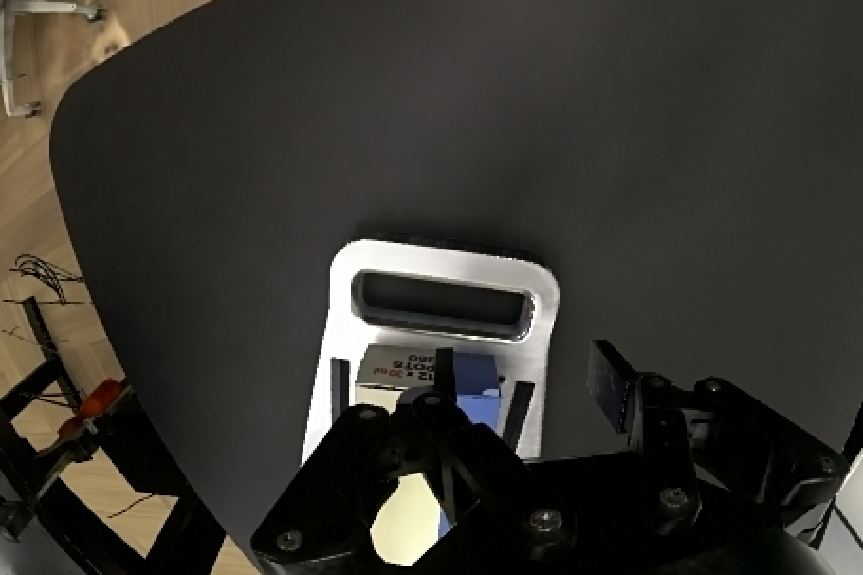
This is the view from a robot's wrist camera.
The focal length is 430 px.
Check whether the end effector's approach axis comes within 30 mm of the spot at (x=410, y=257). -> No
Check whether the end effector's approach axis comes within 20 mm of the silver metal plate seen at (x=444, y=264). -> No
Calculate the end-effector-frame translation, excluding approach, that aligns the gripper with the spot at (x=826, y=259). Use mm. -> Right by 260 mm, then up by 34 mm
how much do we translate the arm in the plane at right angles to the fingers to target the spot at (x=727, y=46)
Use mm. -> Right by 138 mm, then up by 165 mm
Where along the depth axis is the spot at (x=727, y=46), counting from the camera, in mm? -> 187 mm
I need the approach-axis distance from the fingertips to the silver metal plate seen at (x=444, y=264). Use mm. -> 62 mm
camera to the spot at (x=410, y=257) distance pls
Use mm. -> 218 mm
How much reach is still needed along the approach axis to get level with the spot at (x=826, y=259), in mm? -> 75 mm
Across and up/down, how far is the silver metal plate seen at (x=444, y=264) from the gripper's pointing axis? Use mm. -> Left by 31 mm, then up by 27 mm
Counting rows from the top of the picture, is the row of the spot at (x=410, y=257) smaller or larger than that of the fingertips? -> Smaller
